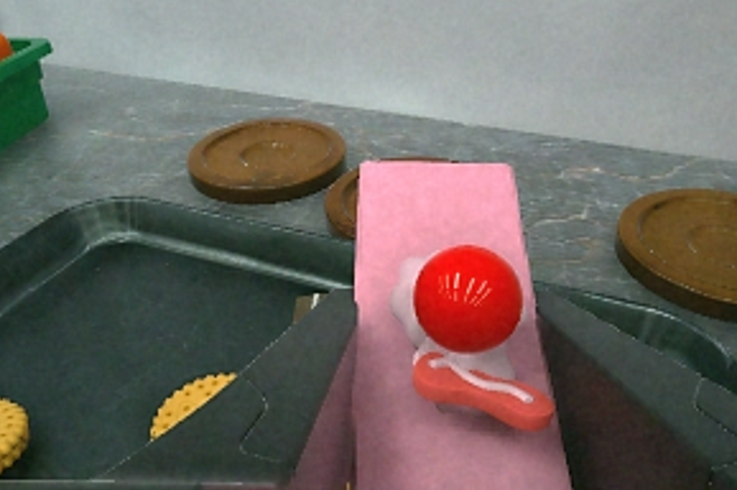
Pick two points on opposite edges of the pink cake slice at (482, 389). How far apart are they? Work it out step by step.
Physical size ≈ 2.7 cm
Opposite edges: (351, 389), (553, 389)
Size in pixels = 553 − 351 = 202 px
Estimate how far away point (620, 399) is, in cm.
7.0
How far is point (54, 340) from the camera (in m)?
0.304
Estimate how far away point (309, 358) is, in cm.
7.7
